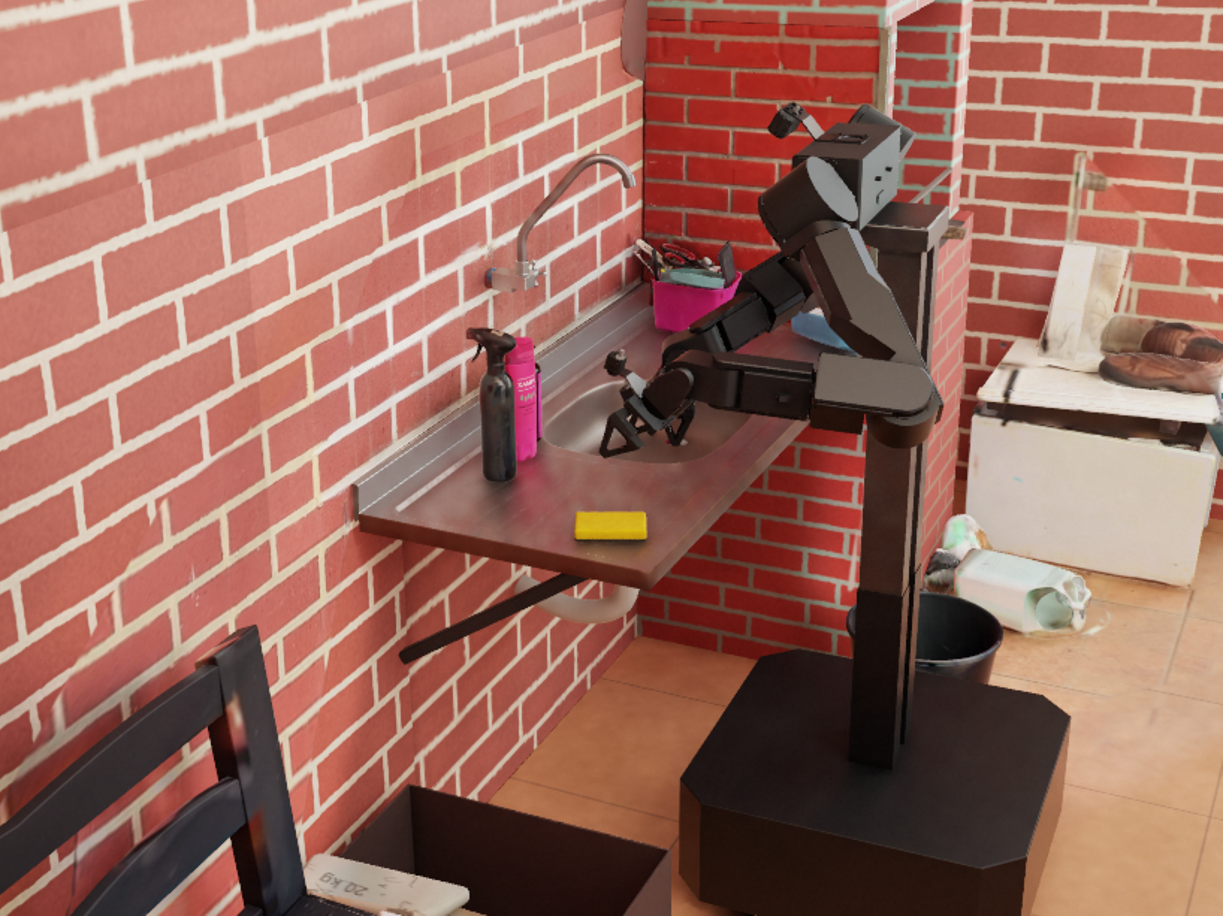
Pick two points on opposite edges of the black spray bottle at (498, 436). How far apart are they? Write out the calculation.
True span: about 18.8 cm
Edge pixels: (496, 376), (500, 482)
Span in the image = sqrt((500 - 496)^2 + (482 - 376)^2) = 106 px
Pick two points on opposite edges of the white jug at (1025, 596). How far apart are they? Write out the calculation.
True span: about 31.1 cm
Edge pixels: (954, 578), (1085, 611)
Span in the image = sqrt((1085 - 954)^2 + (611 - 578)^2) = 135 px
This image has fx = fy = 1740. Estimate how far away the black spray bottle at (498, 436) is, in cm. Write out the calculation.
Distance from the camera = focal length * true span / span in the image = 1740 * 18.8 / 106 = 308.6 cm
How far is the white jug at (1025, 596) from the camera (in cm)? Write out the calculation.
Distance from the camera = focal length * true span / span in the image = 1740 * 31.1 / 135 = 400.8 cm
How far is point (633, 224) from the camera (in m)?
3.710
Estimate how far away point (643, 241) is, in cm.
367.3
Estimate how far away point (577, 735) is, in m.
3.723
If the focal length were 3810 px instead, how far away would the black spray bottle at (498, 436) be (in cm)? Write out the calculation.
Distance from the camera = focal length * true span / span in the image = 3810 * 18.8 / 106 = 675.7 cm
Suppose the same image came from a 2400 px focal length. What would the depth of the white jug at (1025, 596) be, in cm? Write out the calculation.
Distance from the camera = focal length * true span / span in the image = 2400 * 31.1 / 135 = 552.9 cm
